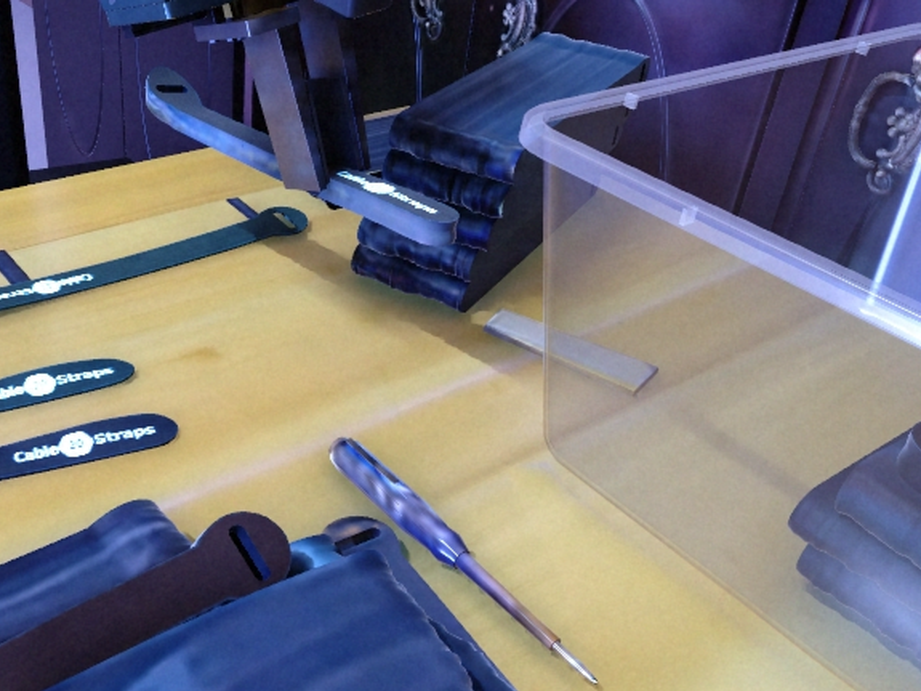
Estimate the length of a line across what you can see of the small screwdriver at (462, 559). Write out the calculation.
True size: about 13.5 cm
Opposite edges: (332, 442), (597, 681)
Size in pixels = sqrt((597 - 332)^2 + (681 - 442)^2) = 357 px
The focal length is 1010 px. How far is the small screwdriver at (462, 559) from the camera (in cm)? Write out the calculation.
Distance = focal length * true size / size in pixels = 1010 * 13.5 / 357 = 38.2 cm
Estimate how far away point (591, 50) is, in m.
0.60
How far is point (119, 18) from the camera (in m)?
0.38
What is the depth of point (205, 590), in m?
0.30
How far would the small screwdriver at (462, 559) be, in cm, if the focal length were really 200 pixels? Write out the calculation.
Distance = focal length * true size / size in pixels = 200 * 13.5 / 357 = 7.6 cm
